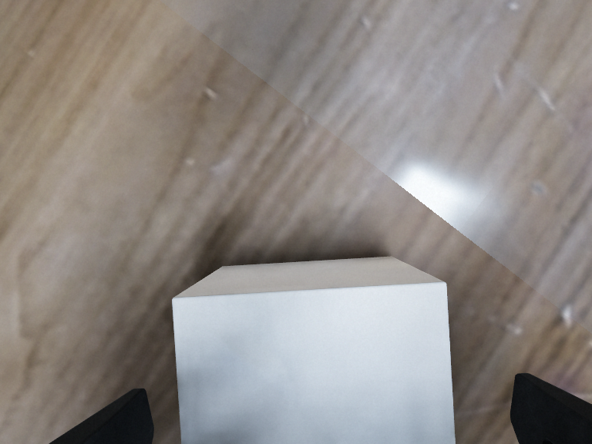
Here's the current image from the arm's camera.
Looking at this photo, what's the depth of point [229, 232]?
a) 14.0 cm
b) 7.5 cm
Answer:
a
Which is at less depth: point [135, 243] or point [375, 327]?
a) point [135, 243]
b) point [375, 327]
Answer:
b
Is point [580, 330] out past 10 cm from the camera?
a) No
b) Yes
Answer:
b
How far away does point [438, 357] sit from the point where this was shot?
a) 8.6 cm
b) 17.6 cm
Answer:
a
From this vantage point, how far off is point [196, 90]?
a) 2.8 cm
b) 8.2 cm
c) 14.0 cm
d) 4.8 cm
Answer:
c
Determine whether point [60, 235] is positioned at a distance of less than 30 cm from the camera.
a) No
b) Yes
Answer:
b
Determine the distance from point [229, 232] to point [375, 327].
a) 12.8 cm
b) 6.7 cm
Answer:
b
